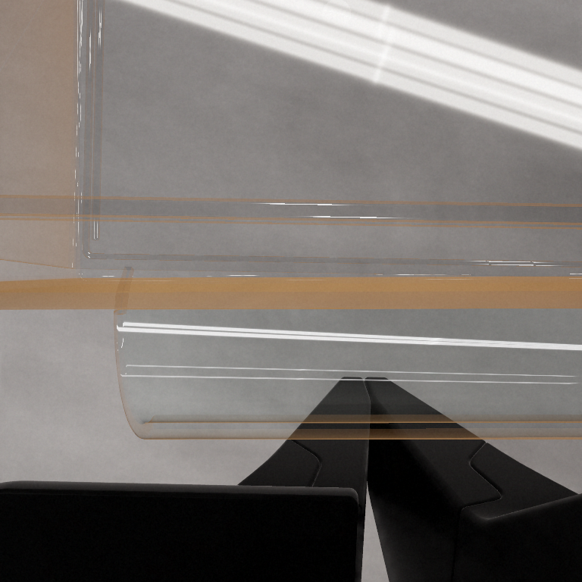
Input: What's the 3D distance the spot at pixel (157, 464) to the spot at pixel (63, 440)? Give it in inches. Roughly is fine.
Output: 1
Input: What's the 3D distance the spot at pixel (249, 464) to the spot at pixel (413, 578)? Give it in inches. Roughly is fine.
Output: 4
Input: the depth at the spot at pixel (249, 464)? Give it in inches. Roughly is fine.
Output: 6
